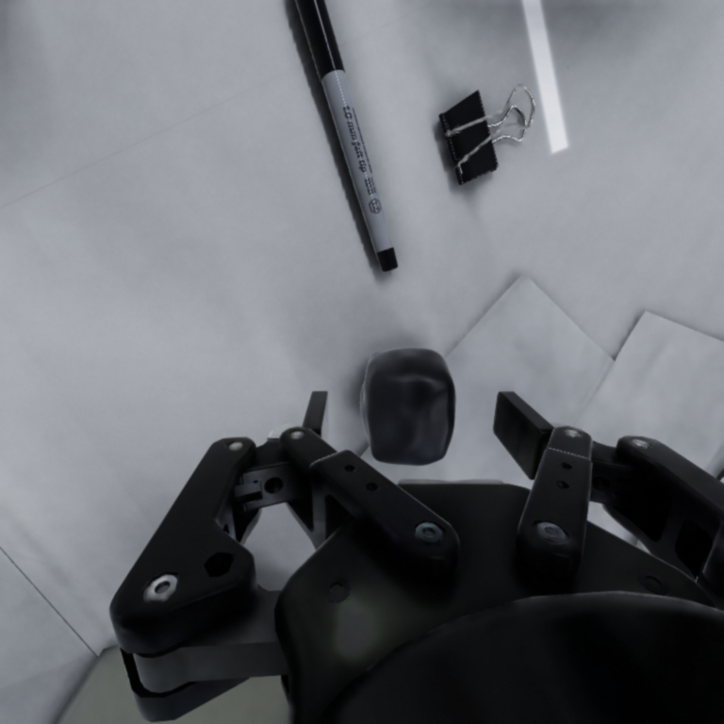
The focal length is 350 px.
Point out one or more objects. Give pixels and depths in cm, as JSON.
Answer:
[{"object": "black rounded block", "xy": [413, 424], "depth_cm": 15.7}, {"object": "black binder clip", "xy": [481, 150], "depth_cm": 16.2}, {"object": "marker pen", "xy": [362, 177], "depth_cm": 16.5}]

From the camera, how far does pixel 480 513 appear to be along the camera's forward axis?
85mm

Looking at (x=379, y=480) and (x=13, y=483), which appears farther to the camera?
(x=13, y=483)

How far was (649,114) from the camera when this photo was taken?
0.172 metres

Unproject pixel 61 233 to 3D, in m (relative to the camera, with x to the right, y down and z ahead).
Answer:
(-0.154, -0.066, 0.178)

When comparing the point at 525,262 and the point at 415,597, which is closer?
the point at 415,597

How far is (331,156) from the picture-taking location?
0.565ft

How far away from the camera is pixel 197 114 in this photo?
165 mm

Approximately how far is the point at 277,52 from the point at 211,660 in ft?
0.719

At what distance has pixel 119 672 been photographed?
23.2 centimetres

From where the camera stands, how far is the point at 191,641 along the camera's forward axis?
6.2 centimetres

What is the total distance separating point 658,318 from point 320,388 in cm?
19.8

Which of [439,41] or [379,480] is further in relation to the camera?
[439,41]

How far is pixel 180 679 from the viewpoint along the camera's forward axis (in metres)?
0.063

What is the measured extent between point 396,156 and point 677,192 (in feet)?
0.492

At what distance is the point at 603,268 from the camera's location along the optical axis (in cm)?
19.2

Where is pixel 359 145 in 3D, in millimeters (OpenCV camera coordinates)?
(-1, -101, 161)

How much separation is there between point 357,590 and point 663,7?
267 millimetres
